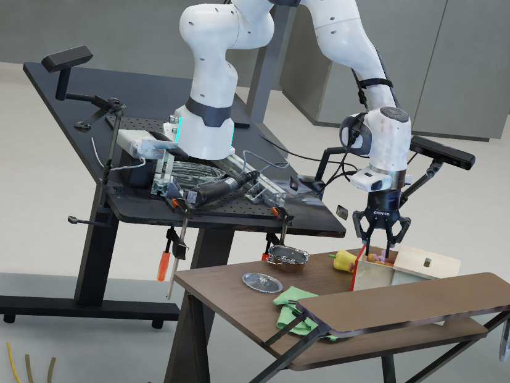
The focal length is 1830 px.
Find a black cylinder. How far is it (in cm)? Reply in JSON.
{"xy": [230, 185], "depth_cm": 454.1}
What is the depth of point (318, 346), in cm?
405.6
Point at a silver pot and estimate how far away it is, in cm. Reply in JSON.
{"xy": [279, 256], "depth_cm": 444.5}
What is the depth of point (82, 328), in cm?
548.3
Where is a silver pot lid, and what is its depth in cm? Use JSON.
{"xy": [253, 280], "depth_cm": 428.3}
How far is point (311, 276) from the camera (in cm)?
439.6
